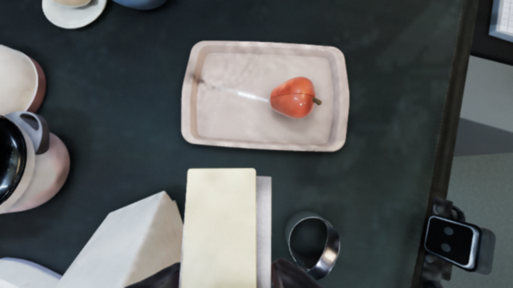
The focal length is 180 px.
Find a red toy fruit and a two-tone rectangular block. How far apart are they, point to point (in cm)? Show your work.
Red toy fruit: at (292, 95), depth ≈ 20.8 cm
Two-tone rectangular block: at (226, 244), depth ≈ 6.2 cm
Difference in the image plane ≈ 10.3 cm
Depth difference = 20.8 - 6.2 = 14.6 cm
Distance = √(difference in the image plane² + depth difference²) = √(10.3² + 14.6²) = 17.9 cm
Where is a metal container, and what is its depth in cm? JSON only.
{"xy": [316, 271], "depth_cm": 16.3}
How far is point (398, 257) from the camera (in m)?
0.228
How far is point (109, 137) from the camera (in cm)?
25.9
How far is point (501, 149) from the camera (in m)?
0.602
